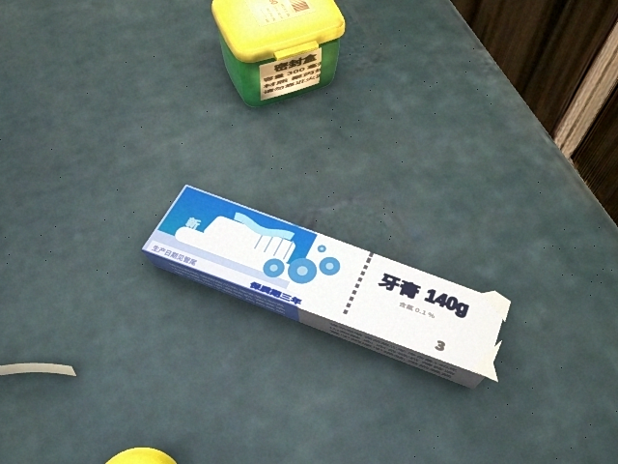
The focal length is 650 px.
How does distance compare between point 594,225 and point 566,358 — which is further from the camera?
point 594,225

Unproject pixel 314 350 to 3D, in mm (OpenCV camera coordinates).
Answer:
(3, 77, 424)

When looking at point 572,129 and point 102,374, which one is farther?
point 572,129

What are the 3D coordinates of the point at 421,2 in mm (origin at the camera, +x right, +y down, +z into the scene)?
(105, -214, 606)

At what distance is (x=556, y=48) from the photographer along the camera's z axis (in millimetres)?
1176

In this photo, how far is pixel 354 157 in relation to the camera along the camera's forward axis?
50.8 cm

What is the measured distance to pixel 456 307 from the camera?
40.3 centimetres

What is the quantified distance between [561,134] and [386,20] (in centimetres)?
83.9

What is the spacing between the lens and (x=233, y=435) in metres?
0.394

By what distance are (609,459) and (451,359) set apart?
115 millimetres

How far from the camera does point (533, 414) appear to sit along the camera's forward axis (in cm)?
40.5

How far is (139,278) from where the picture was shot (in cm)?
44.8

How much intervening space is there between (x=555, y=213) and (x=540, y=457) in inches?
7.17

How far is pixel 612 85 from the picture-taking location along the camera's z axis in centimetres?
115.7

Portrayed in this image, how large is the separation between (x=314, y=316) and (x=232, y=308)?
6.4cm

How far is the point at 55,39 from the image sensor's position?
0.569 meters

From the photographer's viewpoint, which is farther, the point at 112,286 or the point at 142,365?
the point at 112,286
